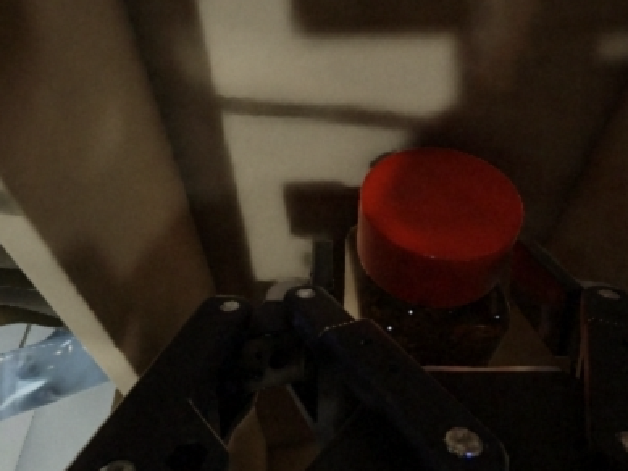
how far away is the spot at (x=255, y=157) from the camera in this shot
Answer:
17.4 centimeters
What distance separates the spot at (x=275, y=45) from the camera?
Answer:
13.9 centimeters
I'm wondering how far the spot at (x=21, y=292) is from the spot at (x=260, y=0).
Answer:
56.2 centimeters
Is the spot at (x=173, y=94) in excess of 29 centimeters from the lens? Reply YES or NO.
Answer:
NO
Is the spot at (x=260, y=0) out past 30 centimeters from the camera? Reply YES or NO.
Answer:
NO
